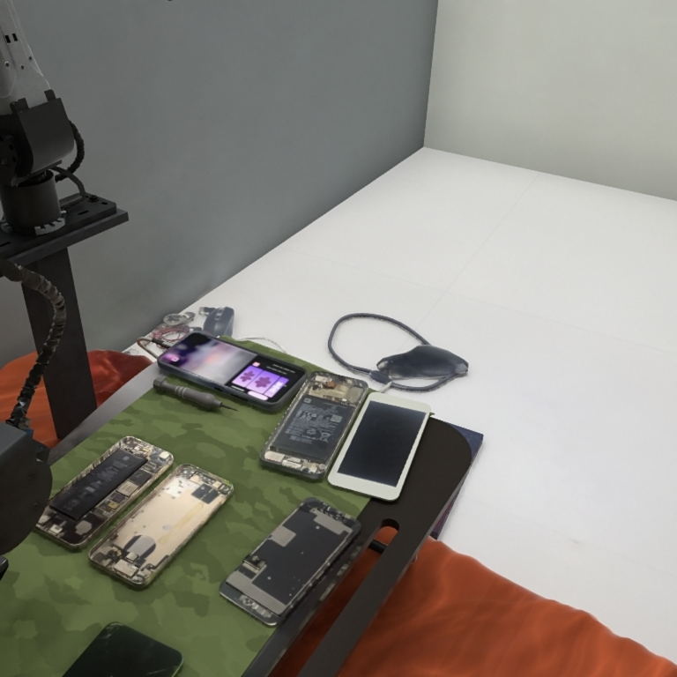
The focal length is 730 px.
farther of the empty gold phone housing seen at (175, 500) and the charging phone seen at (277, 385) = the charging phone
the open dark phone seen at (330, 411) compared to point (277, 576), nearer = point (277, 576)
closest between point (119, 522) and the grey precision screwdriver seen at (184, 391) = point (119, 522)
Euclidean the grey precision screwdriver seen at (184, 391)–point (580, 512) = 665 millimeters
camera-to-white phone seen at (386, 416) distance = 811 millimeters
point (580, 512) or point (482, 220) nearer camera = point (580, 512)
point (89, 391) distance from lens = 1006 millimeters
